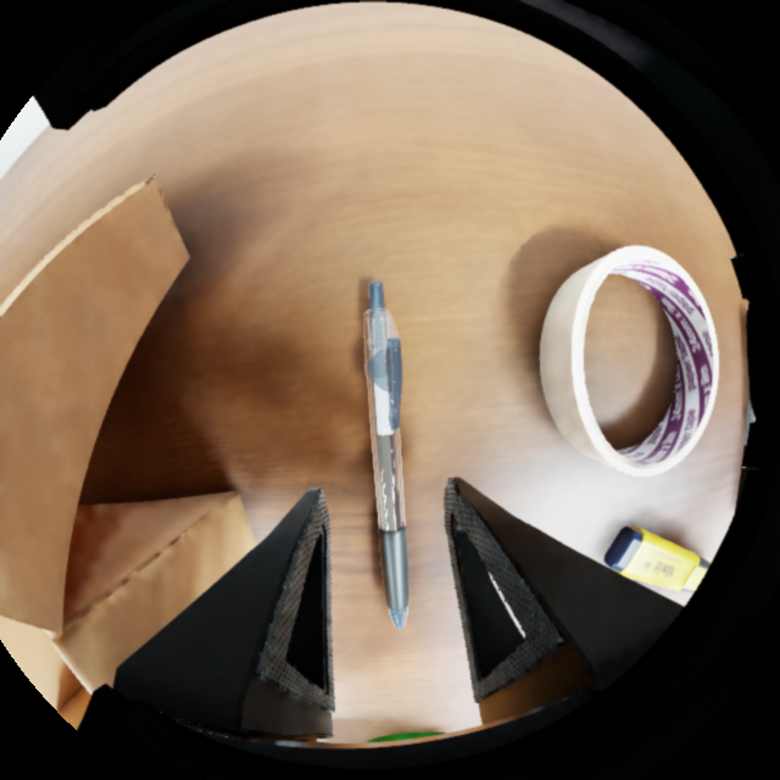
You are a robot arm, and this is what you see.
Prompt: How far is the spot at pixel <513, 199> from where the fingertips are in centimetres?
Response: about 12.6 centimetres

Prompt: How far apart are the jaw tips and the white tape roll at <698, 327> in centimetres?
Response: about 15.3 centimetres

Prompt: How far away from the fingertips is the pen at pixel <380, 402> in centimetres?
Response: about 2.9 centimetres

Prompt: vertical offset, wrist-cam image, gripper line to the spot at pixel <685, 232>
Measure in centimetres.
Response: 10.5 centimetres up

Prompt: To point my fingers straight at the spot at pixel <488, 224>, up or down in my image?
Response: up

Prompt: Is the spot at pixel <488, 224> to the gripper's left or to its right?
Response: right

